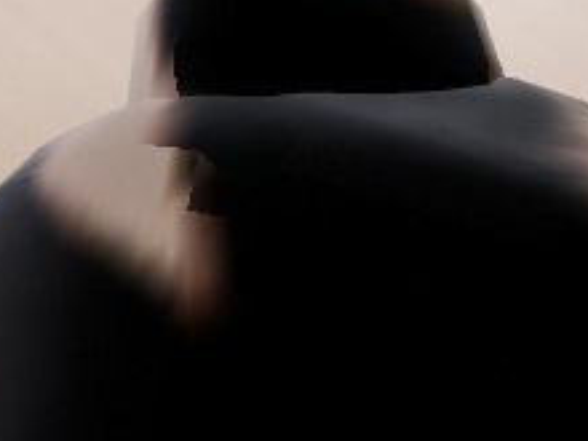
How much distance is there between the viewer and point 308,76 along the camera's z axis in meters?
0.127

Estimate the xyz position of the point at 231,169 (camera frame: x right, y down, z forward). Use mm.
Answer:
(-5, -4, 115)

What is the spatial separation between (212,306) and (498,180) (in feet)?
0.070

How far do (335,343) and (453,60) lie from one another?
0.038 metres

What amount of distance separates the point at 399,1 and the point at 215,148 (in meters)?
0.025

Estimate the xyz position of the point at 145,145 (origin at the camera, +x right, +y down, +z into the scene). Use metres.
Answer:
(-0.012, -0.006, 0.123)

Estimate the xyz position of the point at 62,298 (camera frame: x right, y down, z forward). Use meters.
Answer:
(-0.018, 0.006, 0.121)

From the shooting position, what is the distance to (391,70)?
0.128 metres

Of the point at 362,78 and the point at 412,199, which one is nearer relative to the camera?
the point at 412,199

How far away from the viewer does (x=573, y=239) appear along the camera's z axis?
3.81 inches

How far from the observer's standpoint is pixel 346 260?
104mm

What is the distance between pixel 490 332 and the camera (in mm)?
97

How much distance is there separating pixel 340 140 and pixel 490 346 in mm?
22

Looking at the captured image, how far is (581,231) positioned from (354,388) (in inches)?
0.67

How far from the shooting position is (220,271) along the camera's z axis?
11.0 cm

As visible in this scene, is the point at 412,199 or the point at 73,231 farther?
the point at 73,231

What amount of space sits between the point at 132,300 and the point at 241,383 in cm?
1.3

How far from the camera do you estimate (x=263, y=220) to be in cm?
11.0

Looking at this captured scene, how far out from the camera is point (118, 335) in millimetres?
114

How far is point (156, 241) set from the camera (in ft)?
0.379
